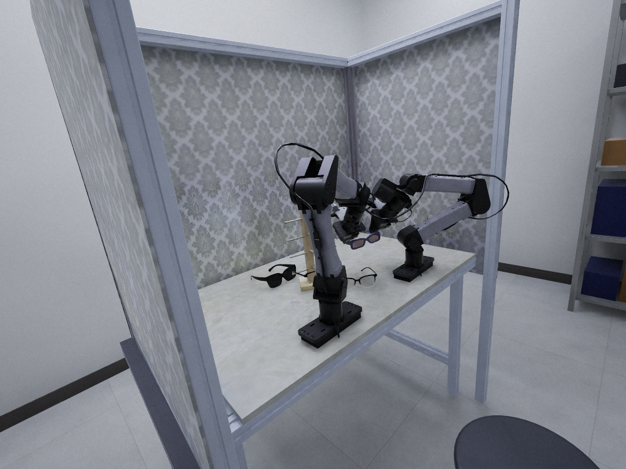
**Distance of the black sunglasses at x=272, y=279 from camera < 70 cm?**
no

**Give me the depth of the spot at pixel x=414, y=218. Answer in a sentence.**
I'd estimate 150 cm.

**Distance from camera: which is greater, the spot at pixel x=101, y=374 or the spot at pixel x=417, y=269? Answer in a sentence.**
The spot at pixel x=101, y=374 sits farther back.

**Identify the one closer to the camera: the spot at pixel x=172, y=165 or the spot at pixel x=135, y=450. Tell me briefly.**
The spot at pixel x=172, y=165.

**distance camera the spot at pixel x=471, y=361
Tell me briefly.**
168 cm from the camera.

